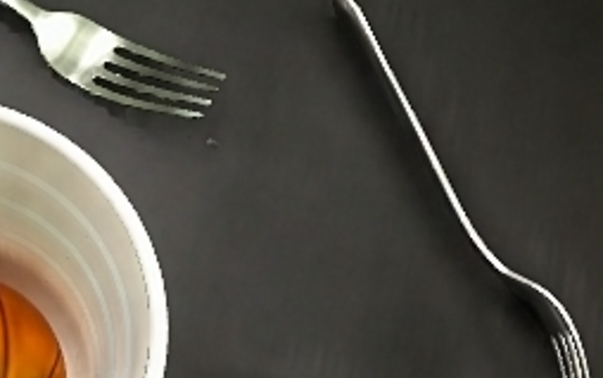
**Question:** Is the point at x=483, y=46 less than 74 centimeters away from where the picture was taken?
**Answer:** Yes

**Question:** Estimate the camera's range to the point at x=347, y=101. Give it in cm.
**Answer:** Roughly 35.1 centimeters

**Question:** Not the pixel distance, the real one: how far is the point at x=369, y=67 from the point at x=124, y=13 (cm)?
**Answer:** Roughly 9.1 centimeters

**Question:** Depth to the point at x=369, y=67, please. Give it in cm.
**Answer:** Roughly 35.4 centimeters

